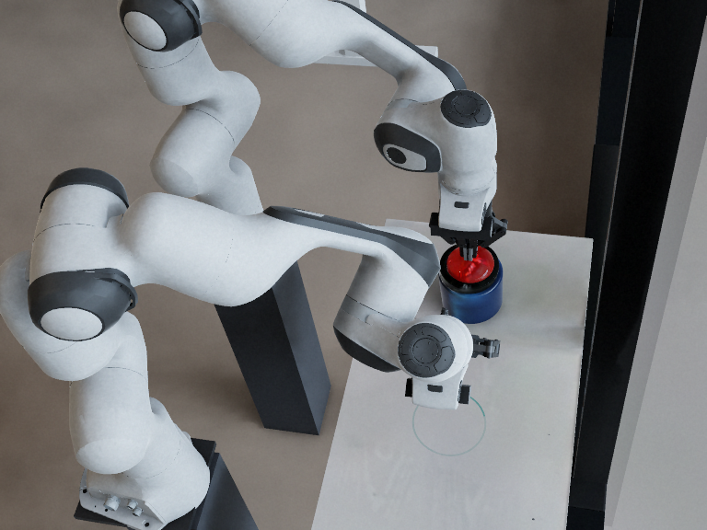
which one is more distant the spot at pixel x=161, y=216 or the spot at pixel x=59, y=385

The spot at pixel x=59, y=385.

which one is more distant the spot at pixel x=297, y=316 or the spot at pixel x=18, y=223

The spot at pixel x=18, y=223.

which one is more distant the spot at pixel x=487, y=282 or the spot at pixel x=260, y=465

The spot at pixel x=260, y=465.

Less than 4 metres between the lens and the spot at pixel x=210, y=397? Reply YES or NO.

YES.

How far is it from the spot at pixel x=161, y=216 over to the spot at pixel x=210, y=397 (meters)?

1.51 metres.

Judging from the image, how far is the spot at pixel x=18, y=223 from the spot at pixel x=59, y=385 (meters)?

0.60 metres.

